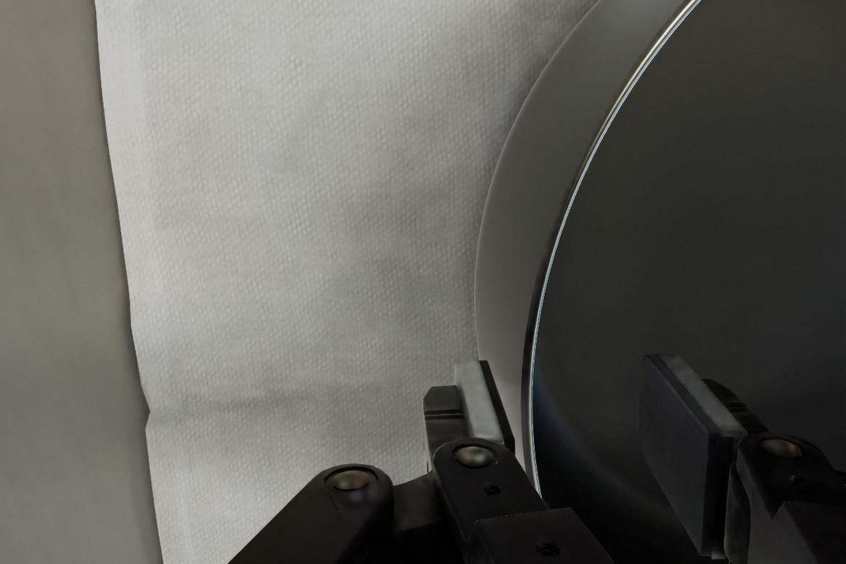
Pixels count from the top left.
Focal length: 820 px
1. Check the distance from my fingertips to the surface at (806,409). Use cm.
16.8 cm
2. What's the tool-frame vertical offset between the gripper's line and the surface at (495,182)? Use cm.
up: 3.4 cm
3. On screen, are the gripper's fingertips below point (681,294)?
yes
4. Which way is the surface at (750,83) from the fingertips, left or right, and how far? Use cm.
right: 8.4 cm
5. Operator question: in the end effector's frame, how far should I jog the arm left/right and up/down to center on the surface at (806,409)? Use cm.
right: 11.5 cm; down: 5.4 cm
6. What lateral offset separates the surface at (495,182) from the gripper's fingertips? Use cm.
left: 0.3 cm
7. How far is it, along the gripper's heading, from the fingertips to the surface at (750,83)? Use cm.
11.0 cm
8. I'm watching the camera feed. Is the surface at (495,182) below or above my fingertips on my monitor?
above
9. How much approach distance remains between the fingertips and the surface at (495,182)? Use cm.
7.4 cm
